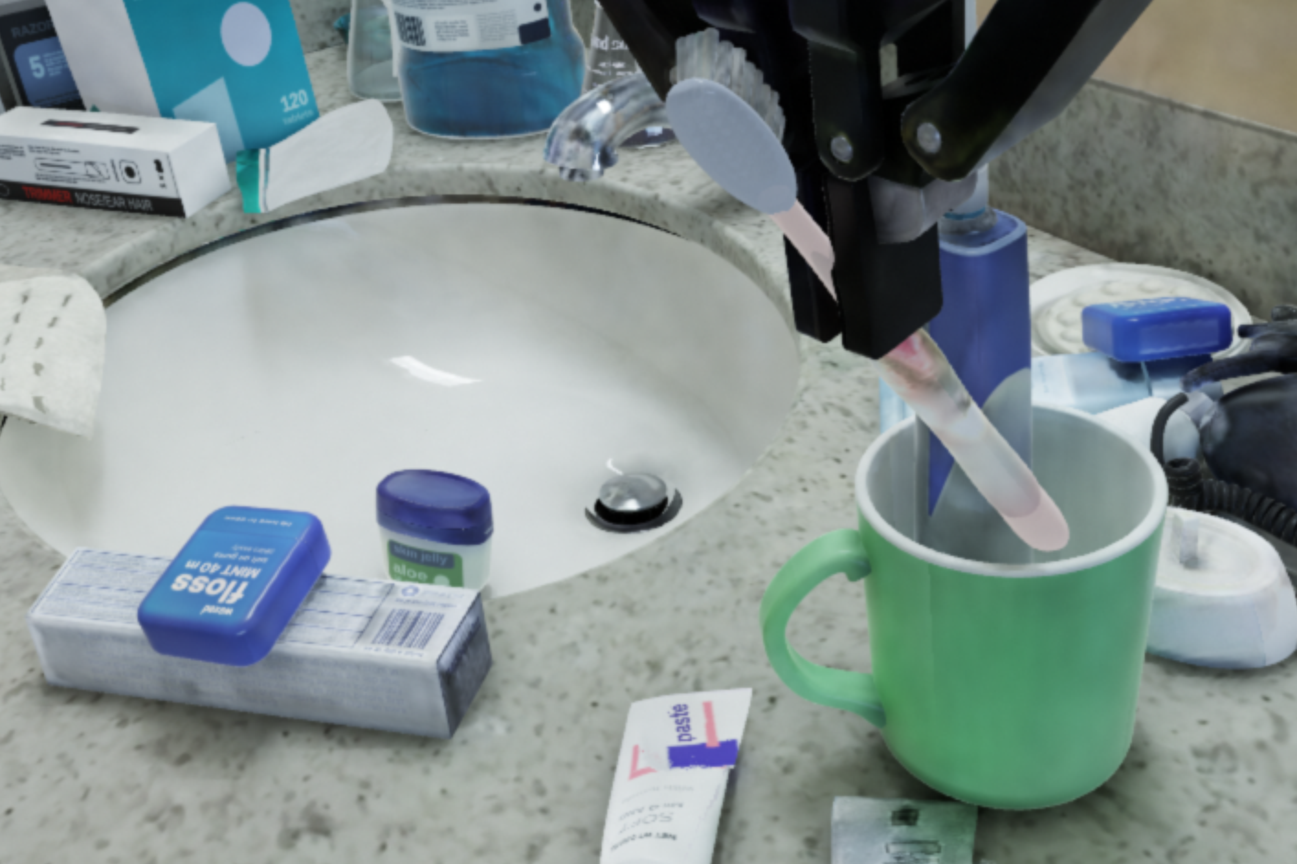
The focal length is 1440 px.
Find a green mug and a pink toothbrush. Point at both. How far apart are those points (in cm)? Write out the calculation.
Green mug: at (987, 731), depth ≈ 36.1 cm
Pink toothbrush: at (714, 94), depth ≈ 22.0 cm
Offset across the image ≈ 15.4 cm
Depth offset = 36.1 − 22.0 = 14.1 cm
Distance = √(offset across the image² + depth offset²) = √(15.4² + 14.1²) = 20.9 cm
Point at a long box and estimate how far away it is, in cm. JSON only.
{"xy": [342, 652], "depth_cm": 42.2}
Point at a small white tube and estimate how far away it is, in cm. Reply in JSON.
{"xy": [683, 822], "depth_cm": 36.4}
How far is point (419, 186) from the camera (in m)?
0.840
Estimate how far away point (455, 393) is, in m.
0.851
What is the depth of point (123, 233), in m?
0.795
